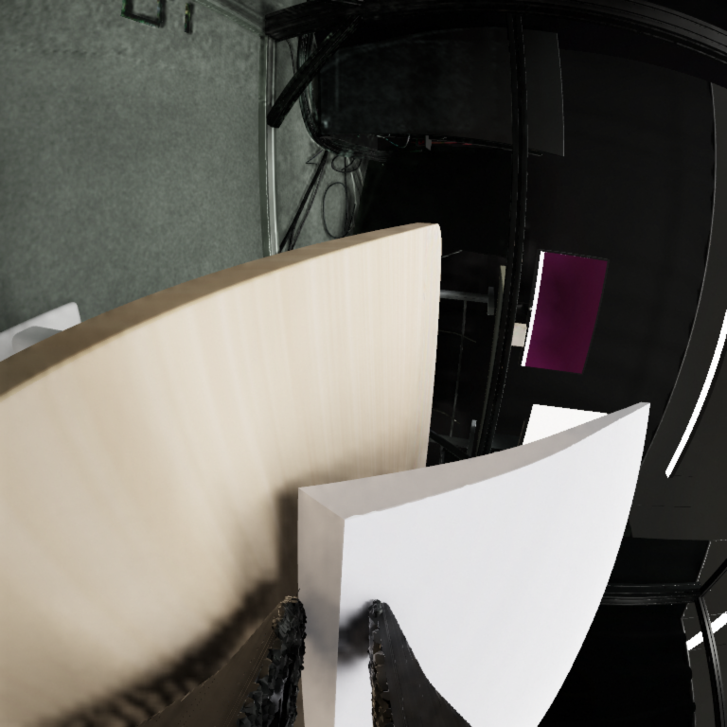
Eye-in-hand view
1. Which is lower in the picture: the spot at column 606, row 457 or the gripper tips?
the gripper tips
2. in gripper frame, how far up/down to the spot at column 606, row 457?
down by 31mm
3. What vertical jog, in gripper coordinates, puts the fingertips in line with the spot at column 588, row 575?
down by 170mm
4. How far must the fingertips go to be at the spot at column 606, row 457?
220mm
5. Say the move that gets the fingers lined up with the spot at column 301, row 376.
left by 9mm; up by 58mm
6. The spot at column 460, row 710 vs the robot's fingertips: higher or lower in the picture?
lower
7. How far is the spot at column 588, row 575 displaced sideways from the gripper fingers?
right by 220mm
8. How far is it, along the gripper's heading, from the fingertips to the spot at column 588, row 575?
133mm
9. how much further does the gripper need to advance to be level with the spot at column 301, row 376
27mm
